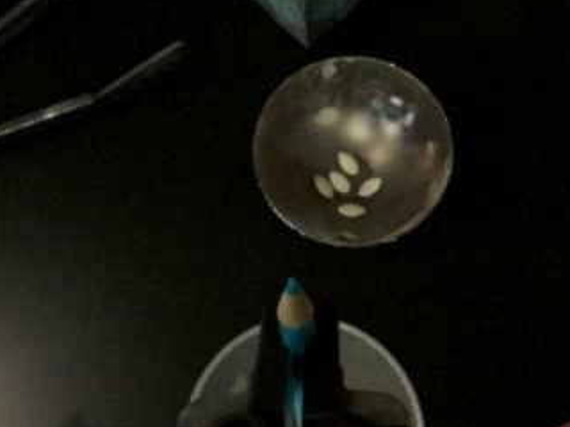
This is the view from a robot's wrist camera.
[INFO] lens-to-pixel 291,89 distance: 486 millimetres
[INFO] sensor-to-shiny bowl seen at 339,118 distance: 515 millimetres
[INFO] pixel 105,408 distance from viewpoint: 494 millimetres
[INFO] estimated 3D distance, the shiny bowl seen at 339,118 to pixel 305,322: 382 millimetres
